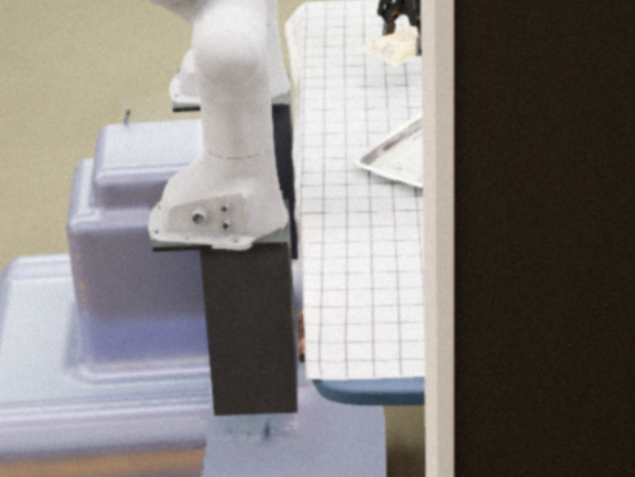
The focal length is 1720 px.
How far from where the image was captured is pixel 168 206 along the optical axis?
8.919ft

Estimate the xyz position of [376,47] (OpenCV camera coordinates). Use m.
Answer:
(0.108, -0.347, 3.141)

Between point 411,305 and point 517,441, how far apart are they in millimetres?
788

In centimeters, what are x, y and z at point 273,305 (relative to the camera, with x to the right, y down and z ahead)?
(-7.0, 10.8, 278.4)

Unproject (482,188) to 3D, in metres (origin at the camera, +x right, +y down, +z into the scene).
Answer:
(0.153, -0.047, 1.603)

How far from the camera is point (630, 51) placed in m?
1.59

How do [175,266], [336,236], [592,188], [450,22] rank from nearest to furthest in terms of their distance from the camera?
[450,22]
[592,188]
[336,236]
[175,266]

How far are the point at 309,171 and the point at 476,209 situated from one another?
1323 millimetres

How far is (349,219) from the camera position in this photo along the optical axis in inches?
109.22

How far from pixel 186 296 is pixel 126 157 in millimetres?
263

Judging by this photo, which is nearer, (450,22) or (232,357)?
(450,22)

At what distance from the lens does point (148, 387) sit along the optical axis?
9.874ft

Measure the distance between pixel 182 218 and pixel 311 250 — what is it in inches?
8.32

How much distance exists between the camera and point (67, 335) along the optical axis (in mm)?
3162

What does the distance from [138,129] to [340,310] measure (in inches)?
26.01

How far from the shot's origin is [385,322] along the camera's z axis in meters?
2.51

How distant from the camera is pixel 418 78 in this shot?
126.96 inches

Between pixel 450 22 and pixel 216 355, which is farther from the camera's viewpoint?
pixel 216 355

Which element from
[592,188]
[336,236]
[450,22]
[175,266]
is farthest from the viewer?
[175,266]

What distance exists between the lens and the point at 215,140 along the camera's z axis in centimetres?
266.2

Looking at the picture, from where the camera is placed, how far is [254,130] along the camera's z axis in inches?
104.37

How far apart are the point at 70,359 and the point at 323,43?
804 millimetres
